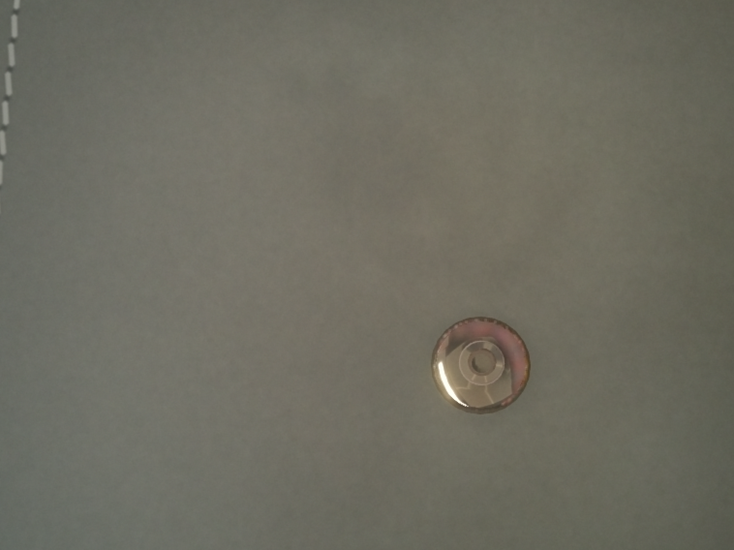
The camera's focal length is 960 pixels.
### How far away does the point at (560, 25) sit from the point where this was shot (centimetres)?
It's 9.7 centimetres away.

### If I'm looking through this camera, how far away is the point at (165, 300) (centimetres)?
Its depth is about 9.5 centimetres.

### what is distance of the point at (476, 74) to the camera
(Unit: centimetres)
It's about 9.7 centimetres away.

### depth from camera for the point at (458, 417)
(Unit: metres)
Roughly 0.091 metres.

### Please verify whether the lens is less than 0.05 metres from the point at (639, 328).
nope

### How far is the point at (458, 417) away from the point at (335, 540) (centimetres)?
Estimated: 1.6 centimetres.

